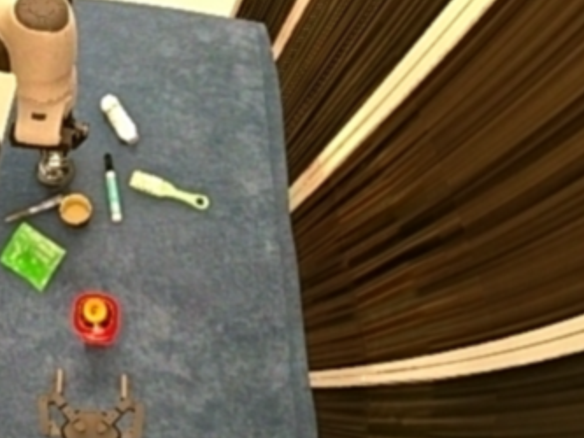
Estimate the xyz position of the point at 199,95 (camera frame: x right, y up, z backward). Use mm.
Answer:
(-219, 291, -942)

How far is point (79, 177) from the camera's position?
75.2 cm

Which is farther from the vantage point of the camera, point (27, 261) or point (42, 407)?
point (27, 261)

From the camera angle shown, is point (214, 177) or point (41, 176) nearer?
point (41, 176)

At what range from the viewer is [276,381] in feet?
2.542

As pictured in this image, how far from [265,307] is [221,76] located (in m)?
0.573

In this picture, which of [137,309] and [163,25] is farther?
[163,25]

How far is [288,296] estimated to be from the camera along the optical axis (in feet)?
2.791

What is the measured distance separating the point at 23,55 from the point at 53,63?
0.039 meters

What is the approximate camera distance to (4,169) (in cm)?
68.6

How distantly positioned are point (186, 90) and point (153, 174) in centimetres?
24.3

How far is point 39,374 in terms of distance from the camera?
1.964ft

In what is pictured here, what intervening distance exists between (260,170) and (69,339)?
21.22 inches

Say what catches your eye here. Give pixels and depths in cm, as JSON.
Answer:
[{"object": "light green brush", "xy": [146, 184], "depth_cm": 78.2}, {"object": "silver call bell", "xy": [49, 174], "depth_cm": 69.5}, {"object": "green packet", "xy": [23, 244], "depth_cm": 65.5}]

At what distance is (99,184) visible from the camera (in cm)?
76.5

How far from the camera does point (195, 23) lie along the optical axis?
3.361 ft

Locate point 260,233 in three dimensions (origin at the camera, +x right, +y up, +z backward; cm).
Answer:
(-6.6, -3.1, -87.7)

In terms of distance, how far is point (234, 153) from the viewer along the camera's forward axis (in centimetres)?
92.3
